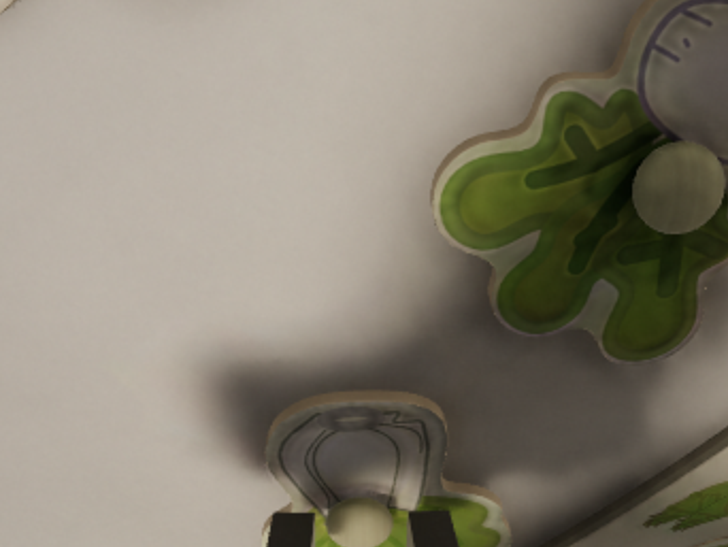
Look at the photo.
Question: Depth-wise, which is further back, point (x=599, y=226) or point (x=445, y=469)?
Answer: point (x=445, y=469)

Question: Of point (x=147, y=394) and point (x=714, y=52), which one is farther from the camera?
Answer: point (x=147, y=394)

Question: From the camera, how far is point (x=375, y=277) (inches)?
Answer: 4.6 inches

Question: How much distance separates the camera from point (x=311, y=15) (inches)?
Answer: 3.7 inches

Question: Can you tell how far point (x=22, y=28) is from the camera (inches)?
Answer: 3.6 inches

